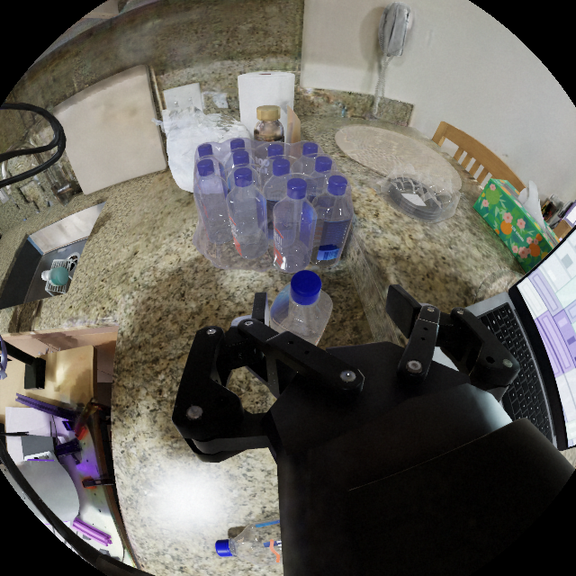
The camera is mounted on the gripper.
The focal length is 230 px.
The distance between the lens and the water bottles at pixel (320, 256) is 41.0 centimeters.
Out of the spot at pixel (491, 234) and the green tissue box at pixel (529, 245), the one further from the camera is the spot at pixel (491, 234).
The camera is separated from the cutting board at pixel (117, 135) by 49.4 centimeters.
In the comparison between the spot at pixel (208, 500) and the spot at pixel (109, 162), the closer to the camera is the spot at pixel (208, 500).
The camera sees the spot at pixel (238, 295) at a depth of 41.0 centimeters.
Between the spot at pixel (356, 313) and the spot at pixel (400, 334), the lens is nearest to the spot at pixel (400, 334).
